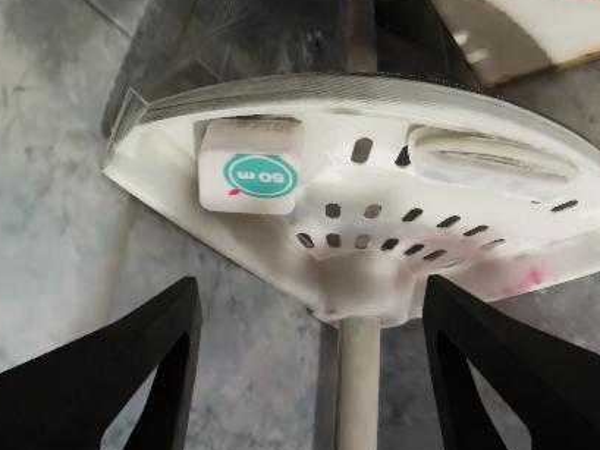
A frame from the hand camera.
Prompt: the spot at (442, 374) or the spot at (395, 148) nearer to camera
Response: the spot at (442, 374)

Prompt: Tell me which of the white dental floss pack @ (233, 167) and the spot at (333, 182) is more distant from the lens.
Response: the spot at (333, 182)

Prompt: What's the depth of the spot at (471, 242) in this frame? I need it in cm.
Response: 24.6 cm

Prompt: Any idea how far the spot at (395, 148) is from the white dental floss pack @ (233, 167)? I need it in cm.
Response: 6.6 cm

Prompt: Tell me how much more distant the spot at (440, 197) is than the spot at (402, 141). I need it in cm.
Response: 3.1 cm

